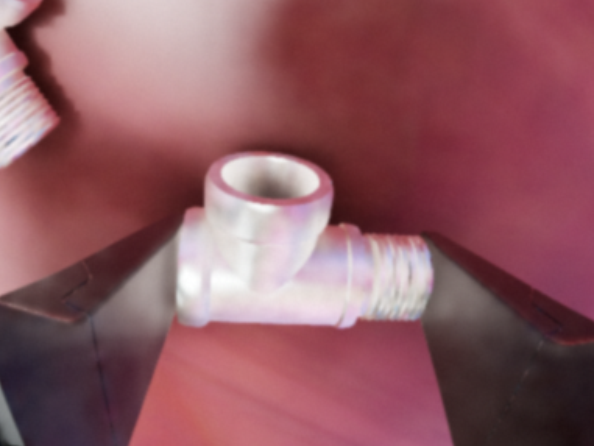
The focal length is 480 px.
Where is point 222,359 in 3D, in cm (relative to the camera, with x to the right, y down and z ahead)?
(-2.3, 4.3, 14.4)

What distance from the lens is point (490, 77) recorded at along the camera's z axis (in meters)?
0.10

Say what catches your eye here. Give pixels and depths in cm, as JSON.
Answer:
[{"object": "silver pipe fitting", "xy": [279, 261], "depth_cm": 9.0}]

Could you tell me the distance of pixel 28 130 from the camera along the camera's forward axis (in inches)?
3.50

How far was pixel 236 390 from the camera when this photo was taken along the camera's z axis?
151 millimetres

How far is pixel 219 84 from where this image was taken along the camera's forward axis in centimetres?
10.3

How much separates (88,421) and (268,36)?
0.272 feet

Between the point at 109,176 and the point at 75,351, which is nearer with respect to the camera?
the point at 75,351

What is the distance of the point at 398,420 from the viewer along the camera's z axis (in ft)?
0.53

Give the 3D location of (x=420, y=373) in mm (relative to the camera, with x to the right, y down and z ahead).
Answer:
(41, 50, 150)

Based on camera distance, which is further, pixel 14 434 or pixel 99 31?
pixel 99 31

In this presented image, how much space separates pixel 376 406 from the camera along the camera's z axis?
157mm

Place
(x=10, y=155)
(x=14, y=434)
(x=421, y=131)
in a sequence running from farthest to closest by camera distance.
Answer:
(x=421, y=131) > (x=10, y=155) > (x=14, y=434)

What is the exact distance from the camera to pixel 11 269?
0.416 ft

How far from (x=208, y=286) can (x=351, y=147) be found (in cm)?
4.7

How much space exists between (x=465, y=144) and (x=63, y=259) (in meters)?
0.11

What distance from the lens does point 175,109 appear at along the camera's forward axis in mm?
106

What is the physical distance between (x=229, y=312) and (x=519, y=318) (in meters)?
0.06
